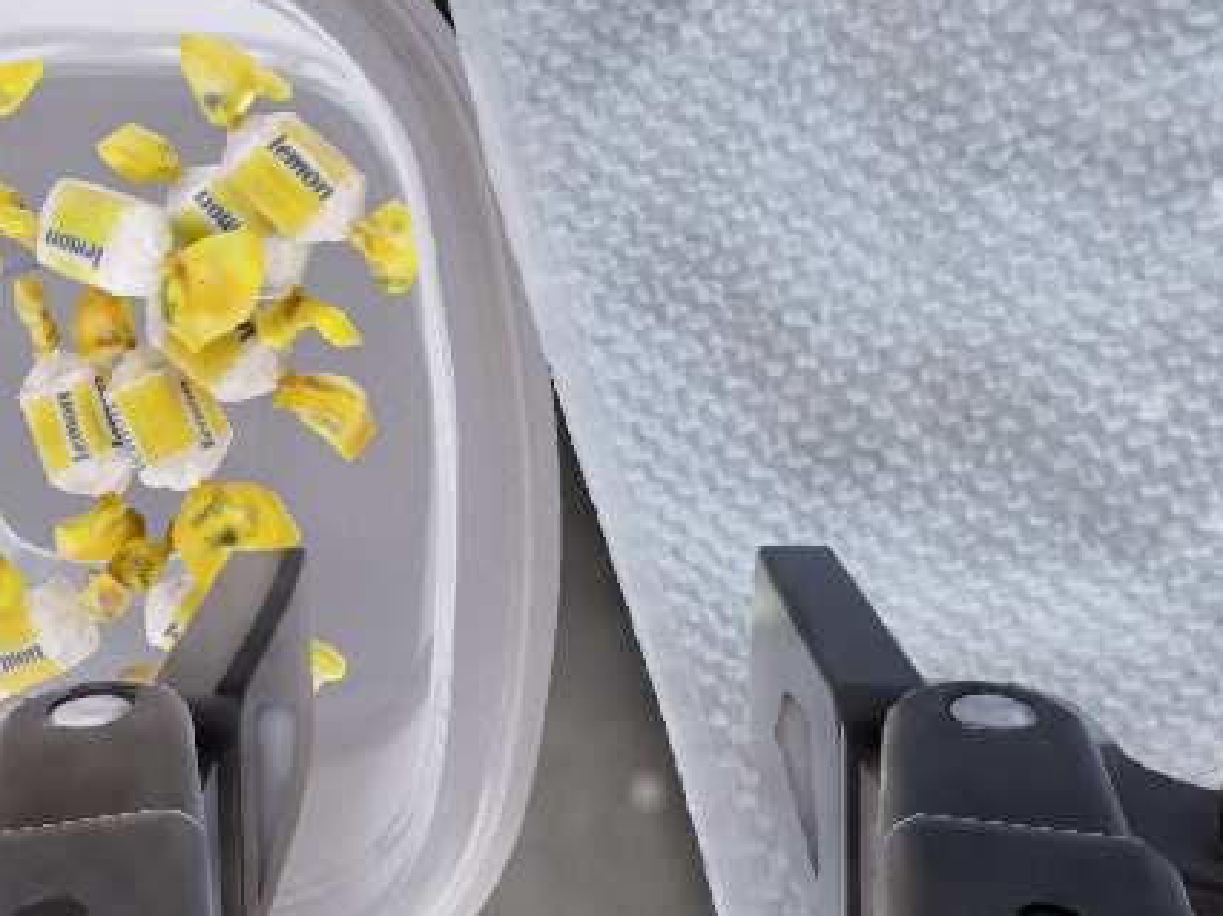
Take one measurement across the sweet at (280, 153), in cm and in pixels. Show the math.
True size ~ 5.4 cm
Edge pixels: (178, 46), (407, 287)
Size in pixels = sqrt((407 - 178)**2 + (287 - 46)**2) = 332 px
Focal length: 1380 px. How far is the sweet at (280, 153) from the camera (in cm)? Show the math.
Depth = focal length * true size / size in pixels = 1380 * 5.4 / 332 = 22.4 cm
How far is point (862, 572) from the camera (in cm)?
21.9
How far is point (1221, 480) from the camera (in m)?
0.208
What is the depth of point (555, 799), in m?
0.248
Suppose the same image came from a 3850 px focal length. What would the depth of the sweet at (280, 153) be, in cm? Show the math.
Depth = focal length * true size / size in pixels = 3850 * 5.4 / 332 = 62.6 cm
